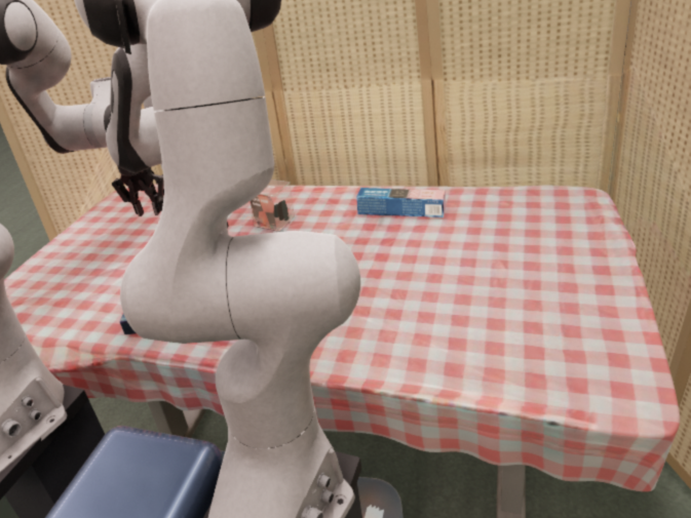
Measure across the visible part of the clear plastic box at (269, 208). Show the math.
Physical size ≈ 10.4 cm
Edge pixels: (251, 212), (292, 205)
Apparent size = √((292 − 251)² + (212 − 205)²) = 42 px
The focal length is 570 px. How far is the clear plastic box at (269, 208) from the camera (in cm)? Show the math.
Distance from the camera = focal length × physical size / apparent size = 570 × 10.4 / 42 = 141.1 cm
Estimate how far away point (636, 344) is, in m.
0.92
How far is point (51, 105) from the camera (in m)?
1.17
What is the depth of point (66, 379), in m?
1.15
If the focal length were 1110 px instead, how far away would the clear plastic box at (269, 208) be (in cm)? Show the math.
Distance from the camera = focal length × physical size / apparent size = 1110 × 10.4 / 42 = 274.9 cm
